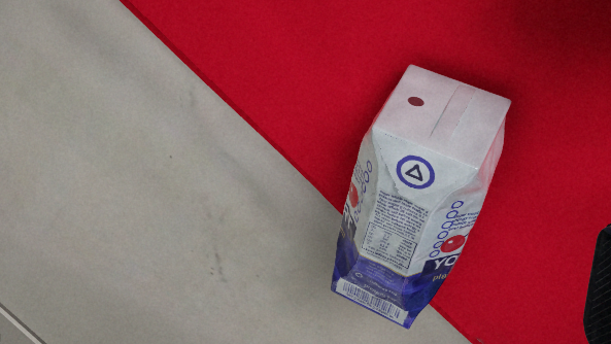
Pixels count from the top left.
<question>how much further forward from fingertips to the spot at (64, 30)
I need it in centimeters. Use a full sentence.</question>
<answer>To be level with the spot at (64, 30), the gripper must still advance 28.5 cm.</answer>
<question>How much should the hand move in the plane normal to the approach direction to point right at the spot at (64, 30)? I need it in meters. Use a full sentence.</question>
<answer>It's 0.111 m left and 0.037 m down in the gripper's frame.</answer>
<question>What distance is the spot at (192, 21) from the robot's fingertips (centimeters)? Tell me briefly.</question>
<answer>The spot at (192, 21) sits 23.7 cm from the gripper's fingertips.</answer>
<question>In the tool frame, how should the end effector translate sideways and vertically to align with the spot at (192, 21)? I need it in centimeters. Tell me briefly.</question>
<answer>Shift 3.8 cm left and 1.8 cm down.</answer>
